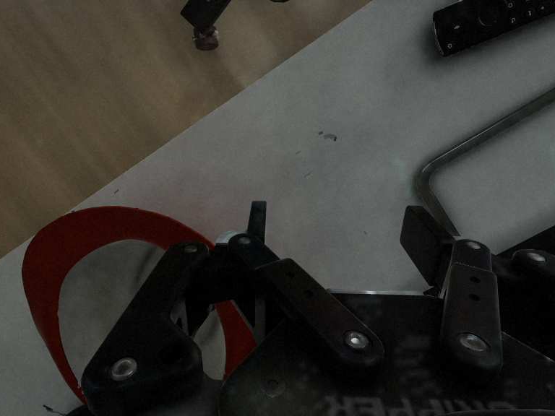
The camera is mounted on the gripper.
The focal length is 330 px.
**Question:** what's the real distance the spot at pixel x=116, y=340 to the spot at pixel x=241, y=295
A rough figure will do. Tell me briefly.
**Answer:** About 2 inches.

**Question:** The spot at pixel x=351, y=118 — depth? A rough figure will do. Tell me briefly.
**Answer:** I'd say 13 inches.

**Question:** How far from the camera would you say the spot at pixel x=9, y=216 is? A rough figure will do. Tell me briefly.
**Answer:** I'd say 40 inches.

**Question:** Compute the norm of the vector from the spot at pixel x=351, y=118 to the spot at pixel x=157, y=162. A rough figure will do. Tell me briefly.
**Answer:** ~8 inches

**Question:** What distance separates the spot at pixel x=241, y=295 from the camera? A rough figure will do. Tell me briefly.
**Answer:** Close to 5 inches.

